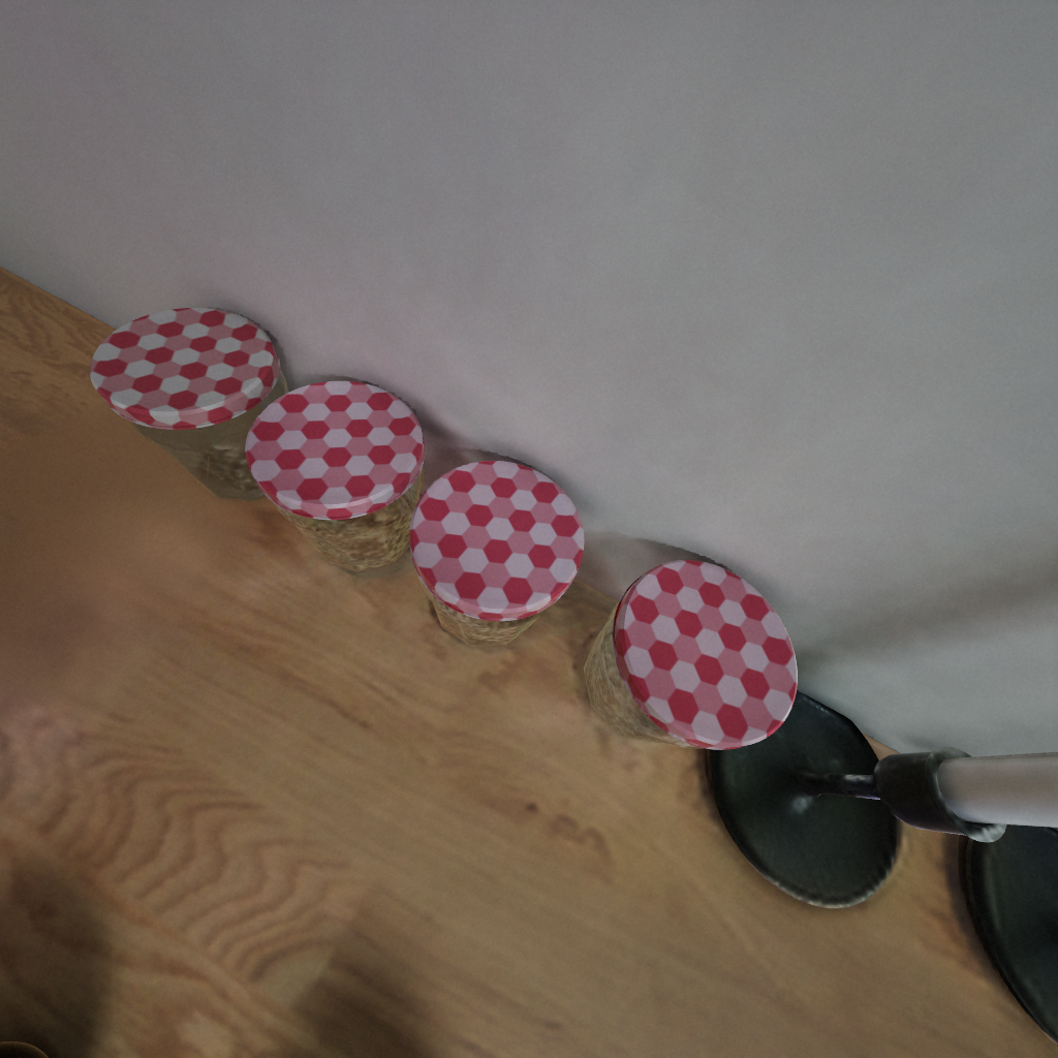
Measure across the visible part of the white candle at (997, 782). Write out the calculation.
Actual size ≈ 2.5 cm
Endpoints: (997, 755), (997, 823)
Size in the image = 823 - 755 = 68 px
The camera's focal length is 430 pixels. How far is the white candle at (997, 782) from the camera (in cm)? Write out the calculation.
Depth = focal length × actual size / size in the image = 430 × 2.5 / 68 = 15.8 cm
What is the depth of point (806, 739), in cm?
26.9
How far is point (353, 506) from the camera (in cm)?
20.6
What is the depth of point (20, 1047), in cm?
15.3
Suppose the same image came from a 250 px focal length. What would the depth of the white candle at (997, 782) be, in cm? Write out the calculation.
Depth = focal length × actual size / size in the image = 250 × 2.5 / 68 = 9.2 cm
